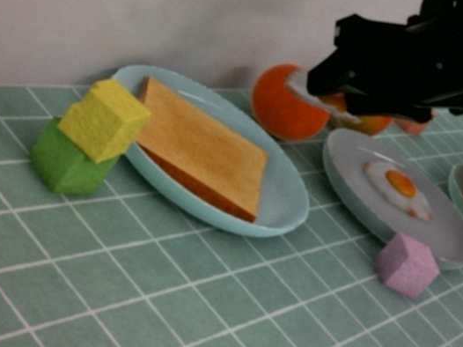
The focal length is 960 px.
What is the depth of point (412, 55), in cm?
67.3
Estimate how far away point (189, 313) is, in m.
0.584
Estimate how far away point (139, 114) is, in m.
0.583
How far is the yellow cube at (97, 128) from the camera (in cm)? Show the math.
Real size ≈ 4.7 cm
Edges: (80, 147), (130, 93)
Apparent size = √((130 - 80)² + (147 - 93)²) = 74 px
Distance from the camera = focal length · real size / apparent size = 960 · 4.7 / 74 = 61.0 cm
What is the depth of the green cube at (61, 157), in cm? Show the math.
Real size ≈ 4.7 cm
Edges: (37, 141), (100, 184)
Apparent size = √((100 - 37)² + (184 - 141)²) = 76 px
Distance from the camera = focal length · real size / apparent size = 960 · 4.7 / 76 = 59.4 cm
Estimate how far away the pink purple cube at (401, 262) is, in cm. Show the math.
Real size ≈ 4.8 cm
Edges: (384, 246), (427, 285)
Apparent size = √((427 - 384)² + (285 - 246)²) = 58 px
Distance from the camera = focal length · real size / apparent size = 960 · 4.8 / 58 = 79.4 cm
